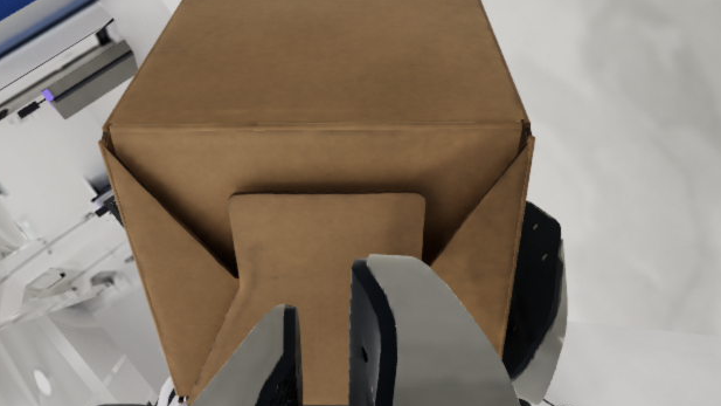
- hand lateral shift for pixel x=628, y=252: 6 inches to the right
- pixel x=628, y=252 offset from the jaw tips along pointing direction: 8 inches
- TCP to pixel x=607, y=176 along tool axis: 8 inches
